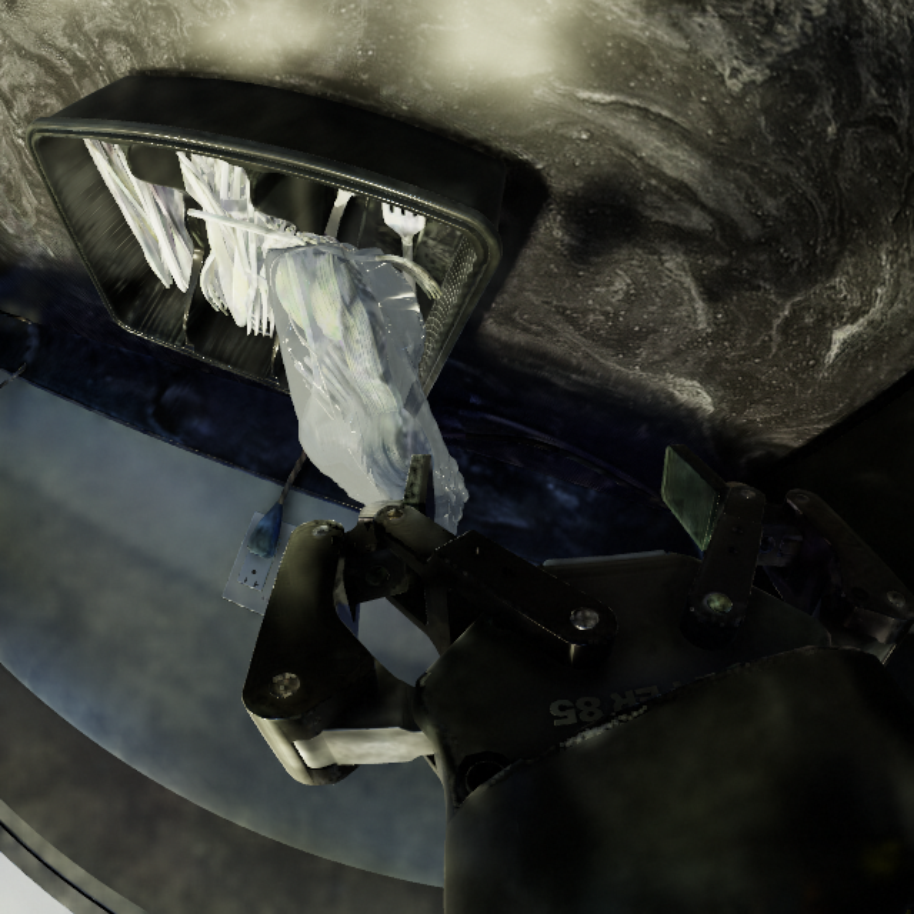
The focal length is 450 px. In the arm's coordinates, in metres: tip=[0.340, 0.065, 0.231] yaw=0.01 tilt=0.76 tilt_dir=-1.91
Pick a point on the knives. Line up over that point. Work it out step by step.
Knives: at (163, 262)
Going straight down, the gripper lands at: (587, 231)
Offset right in the picture: about -0.334 m
Offset up in the picture: about -0.042 m
Picture right, in the arm's axes = (cos(yaw), sin(yaw)) = (cos(0.01), sin(0.01)) = (1.000, 0.010)
Picture up, in the arm's axes = (-sin(yaw), cos(yaw)) = (-0.010, 1.000)
Move = offset right * picture right + offset up * picture up = -0.334 * (1.000, 0.010) + (-0.042) * (-0.010, 1.000) = (-0.334, -0.045) m
New position = tip + move = (0.340, 0.065) + (-0.334, -0.045) = (0.006, 0.020) m
Distance to move = sqrt((-0.334)^2 + (-0.045)^2) = 0.337 m
Lined up before moving (within 0.02 m)? 0.337 >= 0.02, so no
